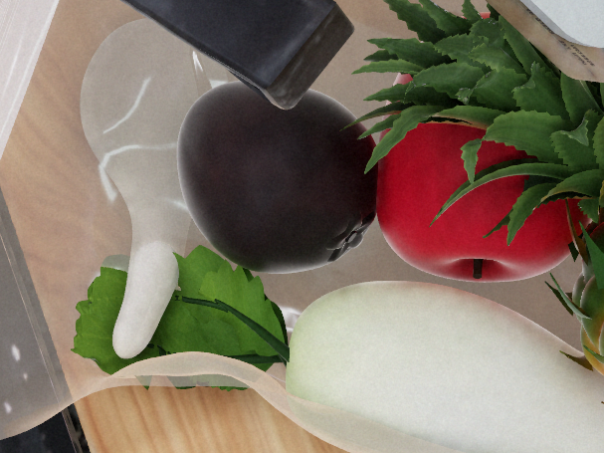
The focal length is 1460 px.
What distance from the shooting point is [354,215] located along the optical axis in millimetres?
418

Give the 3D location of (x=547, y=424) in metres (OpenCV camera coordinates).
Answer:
(0.068, 0.055, 0.404)

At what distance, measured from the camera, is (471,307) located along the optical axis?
16.09 inches

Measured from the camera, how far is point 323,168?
408 mm

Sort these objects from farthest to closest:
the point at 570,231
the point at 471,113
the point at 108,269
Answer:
the point at 108,269 > the point at 570,231 > the point at 471,113

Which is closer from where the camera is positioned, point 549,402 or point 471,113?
point 471,113

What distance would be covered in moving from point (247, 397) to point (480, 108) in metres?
0.139

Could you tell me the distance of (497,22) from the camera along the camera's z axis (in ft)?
1.228

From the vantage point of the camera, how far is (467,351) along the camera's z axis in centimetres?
39.9

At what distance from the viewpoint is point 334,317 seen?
16.09 inches

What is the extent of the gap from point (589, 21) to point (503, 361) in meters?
0.186

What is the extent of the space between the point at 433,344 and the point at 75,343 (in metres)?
0.105

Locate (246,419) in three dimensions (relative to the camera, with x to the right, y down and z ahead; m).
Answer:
(-0.018, 0.061, 0.460)

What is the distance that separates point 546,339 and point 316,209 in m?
0.075

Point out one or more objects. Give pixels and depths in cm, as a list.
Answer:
- food (502, 89): 36.9 cm

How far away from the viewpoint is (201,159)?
41.6 centimetres

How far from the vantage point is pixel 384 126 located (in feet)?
1.262

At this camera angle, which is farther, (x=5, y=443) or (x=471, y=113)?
(x=5, y=443)
